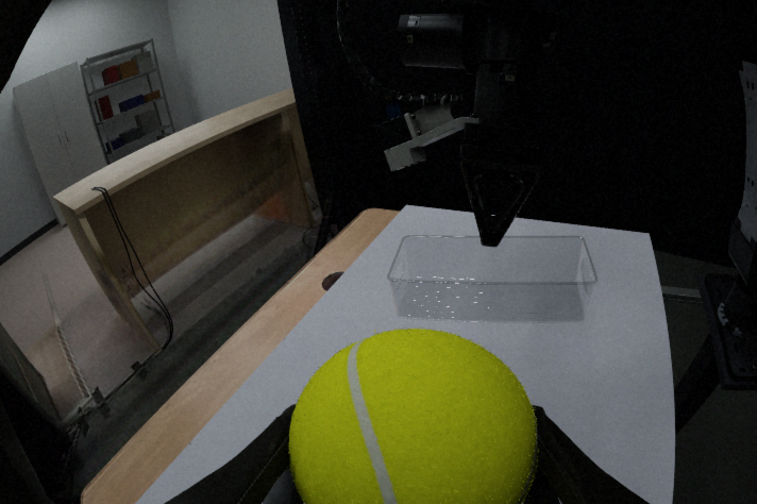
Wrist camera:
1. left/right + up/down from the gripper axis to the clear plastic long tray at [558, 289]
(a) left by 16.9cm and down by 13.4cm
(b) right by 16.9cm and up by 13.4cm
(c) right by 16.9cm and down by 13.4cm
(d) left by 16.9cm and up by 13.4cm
c
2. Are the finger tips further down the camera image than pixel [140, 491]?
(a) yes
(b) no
b
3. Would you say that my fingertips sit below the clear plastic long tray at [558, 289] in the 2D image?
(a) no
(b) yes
b
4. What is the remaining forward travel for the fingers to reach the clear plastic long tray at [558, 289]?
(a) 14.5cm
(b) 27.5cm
b
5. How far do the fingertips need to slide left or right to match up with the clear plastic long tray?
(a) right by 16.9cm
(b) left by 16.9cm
a
